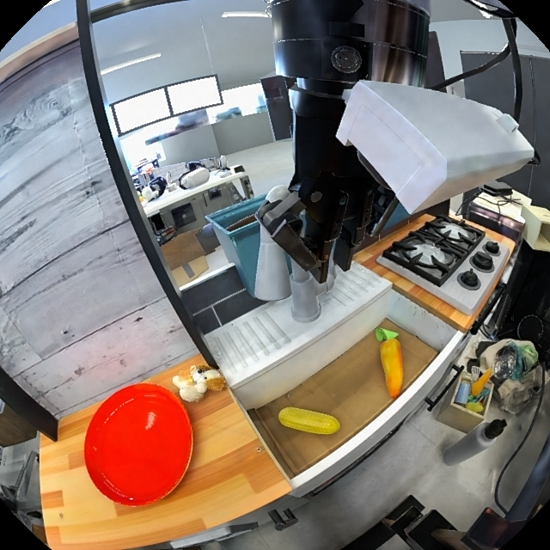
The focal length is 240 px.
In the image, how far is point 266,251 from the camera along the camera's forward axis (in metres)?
0.225

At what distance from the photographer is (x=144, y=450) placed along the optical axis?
0.737 ft

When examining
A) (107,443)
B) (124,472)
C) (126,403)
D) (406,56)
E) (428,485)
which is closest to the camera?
(406,56)

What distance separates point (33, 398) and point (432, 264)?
749 millimetres

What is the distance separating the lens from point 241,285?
387 mm

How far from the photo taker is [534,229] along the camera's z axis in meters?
0.478

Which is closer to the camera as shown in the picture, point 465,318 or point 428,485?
point 465,318

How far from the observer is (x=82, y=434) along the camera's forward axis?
241 millimetres

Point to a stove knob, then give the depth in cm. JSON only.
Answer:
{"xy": [487, 264], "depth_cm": 34.2}

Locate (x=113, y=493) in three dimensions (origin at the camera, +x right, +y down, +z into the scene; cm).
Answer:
(-19.9, 26.9, 16.5)

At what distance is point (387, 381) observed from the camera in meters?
0.337

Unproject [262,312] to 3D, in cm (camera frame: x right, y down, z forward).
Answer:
(-2.1, 6.4, 41.4)

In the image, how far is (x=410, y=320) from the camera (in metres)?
0.398

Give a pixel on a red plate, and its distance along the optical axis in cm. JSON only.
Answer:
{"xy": [126, 461], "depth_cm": 21.1}

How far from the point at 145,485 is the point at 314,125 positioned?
38.4 cm

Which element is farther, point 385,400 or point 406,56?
point 385,400

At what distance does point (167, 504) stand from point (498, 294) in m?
0.684

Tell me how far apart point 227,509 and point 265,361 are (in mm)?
206

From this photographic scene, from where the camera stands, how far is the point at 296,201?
0.151 metres

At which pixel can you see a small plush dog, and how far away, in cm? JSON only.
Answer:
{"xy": [193, 391], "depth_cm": 27.4}

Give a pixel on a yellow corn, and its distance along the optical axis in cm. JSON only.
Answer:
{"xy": [333, 425], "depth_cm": 29.2}

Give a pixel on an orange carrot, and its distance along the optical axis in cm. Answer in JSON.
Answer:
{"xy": [391, 359], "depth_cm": 35.1}
